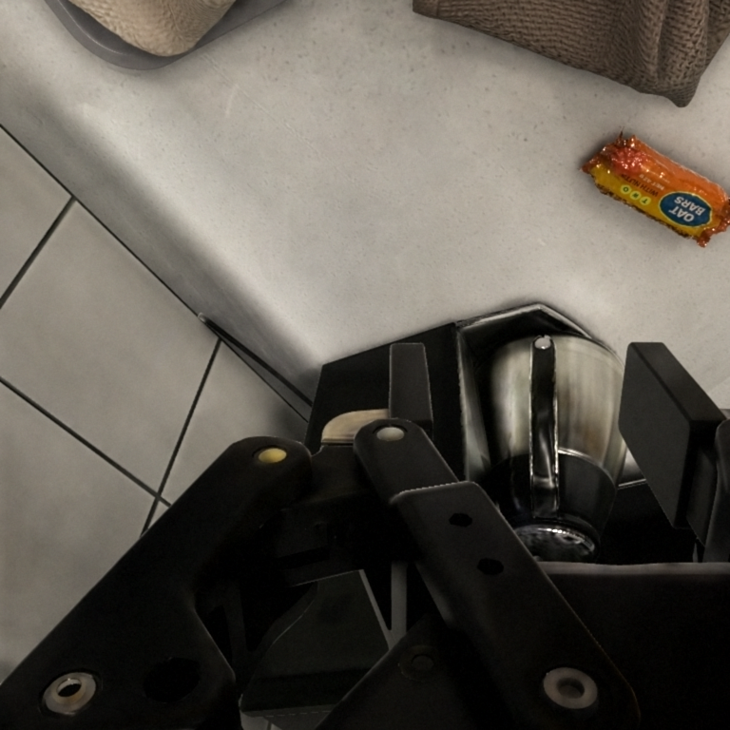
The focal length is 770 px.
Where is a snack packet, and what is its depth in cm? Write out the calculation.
Position in the image: (695, 198)
Edge pixels: (643, 214), (674, 162)
Size in the image = √((674 − 643)² + (214 − 162)²) = 61 px
True size ≈ 4.4 cm
Distance from the camera = focal length × true size ÷ size in the image = 770 × 4.4 ÷ 61 = 55.5 cm
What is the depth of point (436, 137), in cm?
61.4
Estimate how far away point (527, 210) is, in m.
0.651
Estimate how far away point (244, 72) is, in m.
0.599
